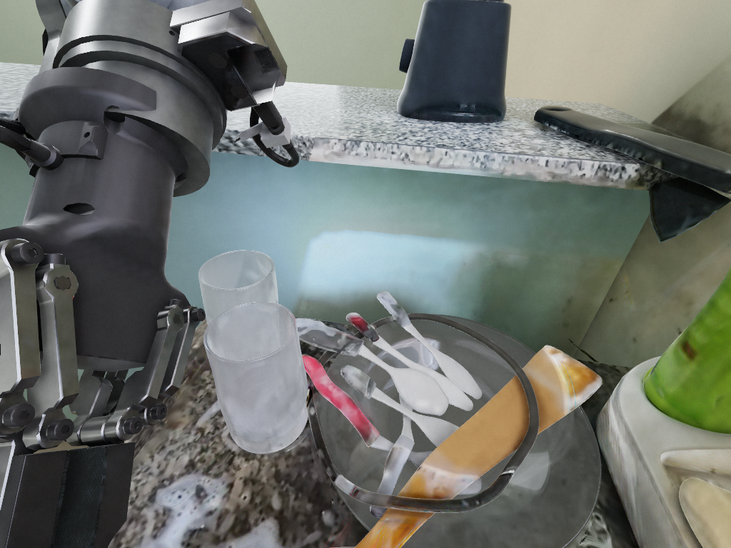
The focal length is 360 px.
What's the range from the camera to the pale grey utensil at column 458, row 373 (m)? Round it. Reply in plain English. The pale grey utensil at column 458, row 373 has a depth from the camera of 0.36 meters.
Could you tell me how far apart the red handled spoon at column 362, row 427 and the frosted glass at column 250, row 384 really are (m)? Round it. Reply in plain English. Straight-line distance, the red handled spoon at column 362, row 427 to the frosted glass at column 250, row 384: 0.10 meters.
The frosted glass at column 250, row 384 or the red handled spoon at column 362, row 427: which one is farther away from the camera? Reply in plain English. Comparing the frosted glass at column 250, row 384 with the red handled spoon at column 362, row 427, the object at greater depth is the red handled spoon.
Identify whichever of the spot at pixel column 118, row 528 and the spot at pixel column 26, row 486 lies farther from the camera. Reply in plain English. Measured from the camera, the farther of the spot at pixel column 118, row 528 and the spot at pixel column 26, row 486 is the spot at pixel column 118, row 528.
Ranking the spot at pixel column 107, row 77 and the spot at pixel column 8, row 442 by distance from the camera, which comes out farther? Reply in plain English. Measured from the camera, the farther of the spot at pixel column 107, row 77 and the spot at pixel column 8, row 442 is the spot at pixel column 107, row 77.
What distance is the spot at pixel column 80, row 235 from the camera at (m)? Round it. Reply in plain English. The spot at pixel column 80, row 235 has a depth from the camera of 0.13 meters.
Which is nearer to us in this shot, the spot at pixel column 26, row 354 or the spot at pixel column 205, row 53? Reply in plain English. The nearer to the camera, of the spot at pixel column 26, row 354 and the spot at pixel column 205, row 53, is the spot at pixel column 26, row 354.
